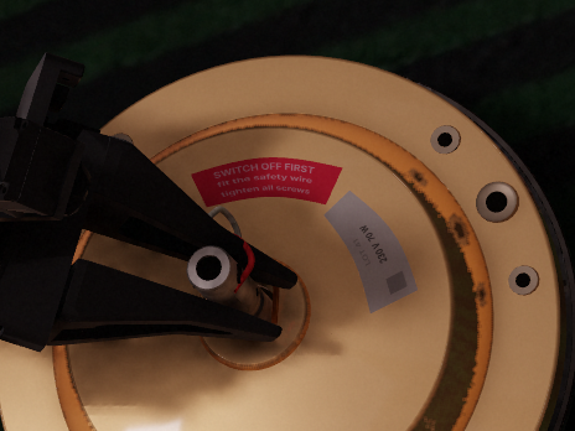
Length of the straight line joining the spot at pixel 321,144 and the spot at pixel 213,139? [m]
0.04
What's the range from the camera to the spot at pixel 321,144? [m]
1.50
Measure the spot at pixel 84,204 to the spot at pixel 202,405, straight line. [m]
0.10
Need depth of the spot at pixel 202,405 from the camera. [m]
1.48
What's the camera's distance to the spot at pixel 213,139? [m]
1.51
